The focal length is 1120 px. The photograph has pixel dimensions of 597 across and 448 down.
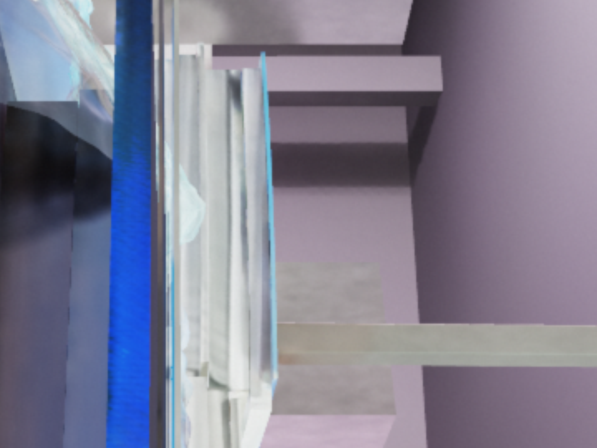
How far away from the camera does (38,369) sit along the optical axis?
401 millimetres

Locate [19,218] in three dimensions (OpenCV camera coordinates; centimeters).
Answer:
(-10.9, -0.2, 42.9)

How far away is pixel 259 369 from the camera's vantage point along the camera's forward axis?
2.358ft

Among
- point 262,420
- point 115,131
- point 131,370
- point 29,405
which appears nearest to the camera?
point 131,370

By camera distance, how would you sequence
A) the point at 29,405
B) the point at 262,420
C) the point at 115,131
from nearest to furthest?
1. the point at 115,131
2. the point at 29,405
3. the point at 262,420

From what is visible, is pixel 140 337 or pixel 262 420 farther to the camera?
pixel 262 420

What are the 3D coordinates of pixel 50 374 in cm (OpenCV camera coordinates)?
(-9.0, 5.5, 40.0)

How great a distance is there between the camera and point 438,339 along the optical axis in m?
1.44

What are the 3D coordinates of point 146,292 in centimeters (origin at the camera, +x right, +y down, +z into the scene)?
(-3.9, 1.8, 28.6)

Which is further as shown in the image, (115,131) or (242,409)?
(242,409)

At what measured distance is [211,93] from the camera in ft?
2.67

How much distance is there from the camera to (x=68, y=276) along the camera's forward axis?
42.0cm

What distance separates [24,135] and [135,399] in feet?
0.67

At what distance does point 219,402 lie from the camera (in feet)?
2.27

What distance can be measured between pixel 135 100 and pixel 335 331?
1.14 m

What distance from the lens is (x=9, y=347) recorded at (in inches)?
15.88

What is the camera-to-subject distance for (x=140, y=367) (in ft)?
0.91

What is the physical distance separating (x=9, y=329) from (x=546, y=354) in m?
1.13

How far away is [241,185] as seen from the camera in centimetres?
78.2

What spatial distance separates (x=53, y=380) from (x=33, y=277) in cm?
4.3

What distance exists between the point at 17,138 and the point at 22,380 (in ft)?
0.34

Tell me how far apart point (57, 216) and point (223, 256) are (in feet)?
1.07

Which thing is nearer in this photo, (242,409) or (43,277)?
(43,277)
